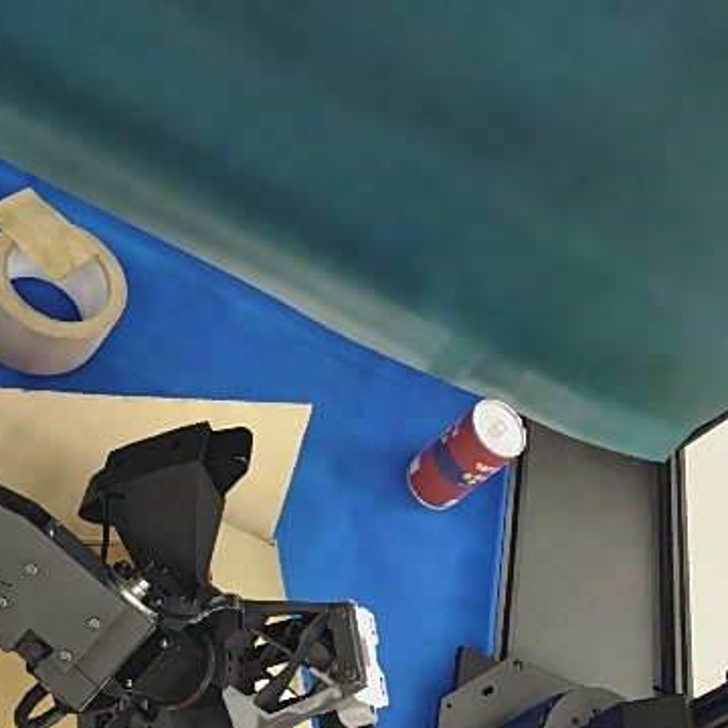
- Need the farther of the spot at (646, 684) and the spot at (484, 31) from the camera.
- The spot at (646, 684).
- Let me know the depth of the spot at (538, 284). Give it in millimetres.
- 1053 millimetres.
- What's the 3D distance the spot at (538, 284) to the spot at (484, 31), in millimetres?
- 254 millimetres.
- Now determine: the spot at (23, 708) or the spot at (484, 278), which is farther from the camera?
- The spot at (484, 278).
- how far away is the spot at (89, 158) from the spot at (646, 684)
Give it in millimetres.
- 662 millimetres.
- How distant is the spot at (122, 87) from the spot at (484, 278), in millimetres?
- 346 millimetres.
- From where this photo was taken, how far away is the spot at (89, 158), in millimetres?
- 1007 millimetres.
